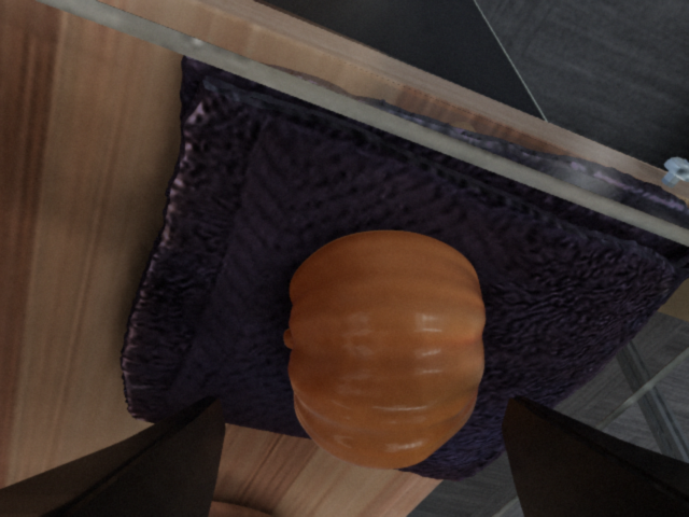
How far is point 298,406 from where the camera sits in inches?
5.03

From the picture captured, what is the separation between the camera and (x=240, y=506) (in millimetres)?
208

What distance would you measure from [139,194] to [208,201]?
0.82 inches

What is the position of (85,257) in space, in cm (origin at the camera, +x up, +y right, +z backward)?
(0.0, -6.0, -13.7)

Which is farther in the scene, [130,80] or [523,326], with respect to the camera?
[523,326]

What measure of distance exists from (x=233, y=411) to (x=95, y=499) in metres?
0.094

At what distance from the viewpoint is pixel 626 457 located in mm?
81

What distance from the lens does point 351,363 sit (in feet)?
0.370

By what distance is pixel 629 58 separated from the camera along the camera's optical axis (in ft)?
2.158

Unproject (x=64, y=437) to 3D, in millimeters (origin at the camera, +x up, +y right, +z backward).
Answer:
(-56, -88, -183)

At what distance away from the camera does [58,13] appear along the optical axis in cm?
10.1

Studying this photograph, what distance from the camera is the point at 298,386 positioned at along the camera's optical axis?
0.120 meters

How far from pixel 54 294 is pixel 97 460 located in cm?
7.7

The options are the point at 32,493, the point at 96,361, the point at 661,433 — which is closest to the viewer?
the point at 32,493

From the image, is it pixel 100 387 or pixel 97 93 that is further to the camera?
pixel 100 387

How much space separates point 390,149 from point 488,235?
28 millimetres

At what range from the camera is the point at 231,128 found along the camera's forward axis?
10.4 cm

